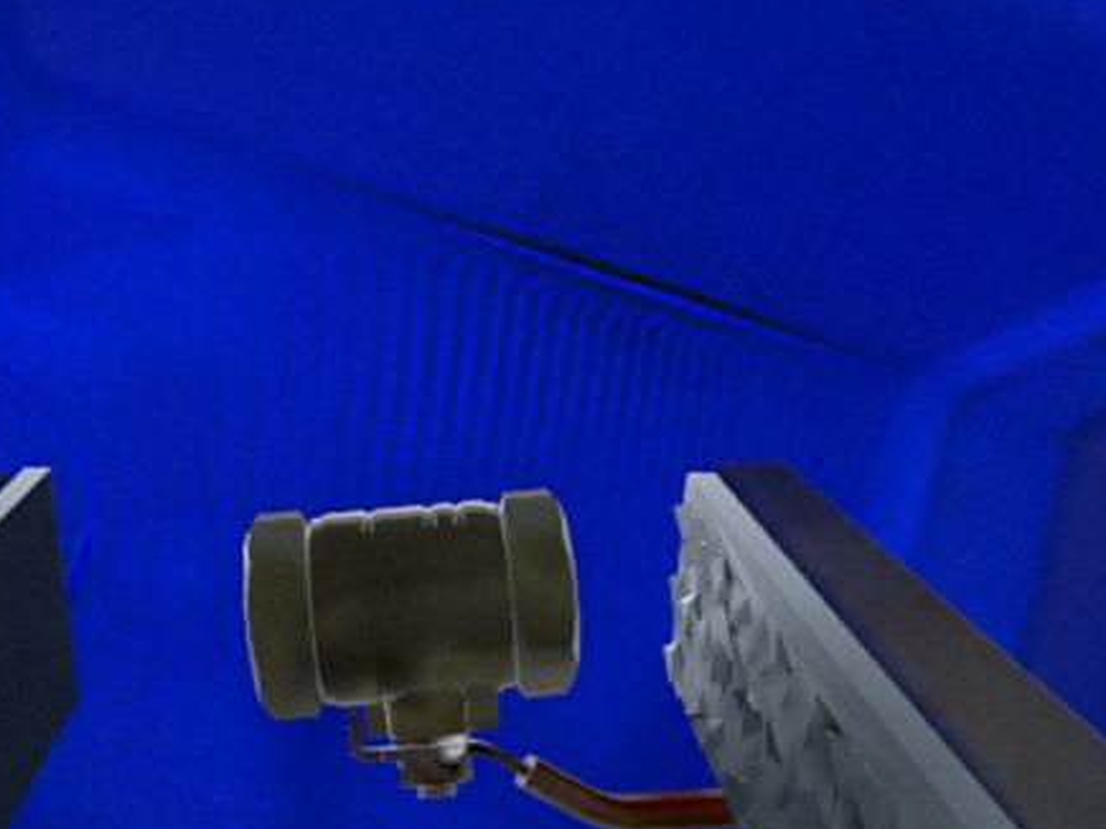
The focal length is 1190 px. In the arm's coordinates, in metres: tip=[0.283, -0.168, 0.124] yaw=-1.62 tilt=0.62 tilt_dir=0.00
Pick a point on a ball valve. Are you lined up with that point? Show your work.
Ball valve: at (369, 631)
Going straight down, the gripper lands at: (409, 721)
Offset right in the picture ≈ -0.006 m
Offset up in the picture ≈ 0.012 m
Picture right, in the arm's axes = (cos(yaw), sin(yaw)) = (cos(-1.62), sin(-1.62)) = (-0.049, -0.999)
Picture up, in the arm's axes = (-sin(yaw), cos(yaw)) = (0.999, -0.049)
Move = offset right * picture right + offset up * picture up = -0.006 * (-0.049, -0.999) + 0.012 * (0.999, -0.049) = (0.012, 0.005) m
New position = tip + move = (0.283, -0.168) + (0.012, 0.005) = (0.295, -0.163) m
Length of the move = sqrt(0.012^2 + 0.005^2) = 0.013 m
Lined up (within 0.02 m)? 0.013 < 0.02, so yes
